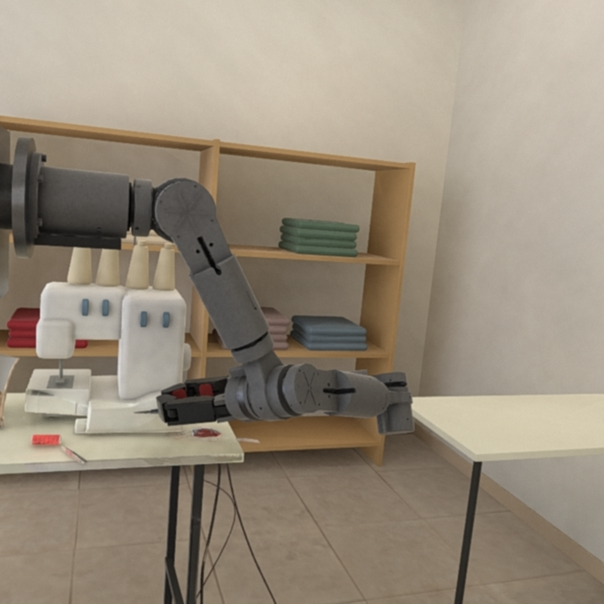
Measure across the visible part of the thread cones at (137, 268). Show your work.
Real span ≈ 9.8 cm
Opposite edges: (137, 245), (137, 290)
Span in the image = 290 - 245 = 45 px
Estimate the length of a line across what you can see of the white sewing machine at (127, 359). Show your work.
Real span ≈ 31.8 cm
Opposite edges: (37, 355), (190, 363)
Span in the image = √((190 - 37)² + (363 - 355)²) = 153 px
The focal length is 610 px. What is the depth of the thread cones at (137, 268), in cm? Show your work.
Distance = focal length · real span / span in the image = 610 · 9.8 / 45 = 132.8 cm
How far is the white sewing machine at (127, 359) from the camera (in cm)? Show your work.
Distance = focal length · real span / span in the image = 610 · 31.8 / 153 = 126.8 cm
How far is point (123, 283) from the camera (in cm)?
289.3
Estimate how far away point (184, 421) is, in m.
1.097
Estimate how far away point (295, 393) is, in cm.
88.0
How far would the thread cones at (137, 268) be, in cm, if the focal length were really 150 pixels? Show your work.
Distance = focal length · real span / span in the image = 150 · 9.8 / 45 = 32.7 cm
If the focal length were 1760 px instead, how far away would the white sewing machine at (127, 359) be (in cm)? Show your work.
Distance = focal length · real span / span in the image = 1760 · 31.8 / 153 = 365.8 cm
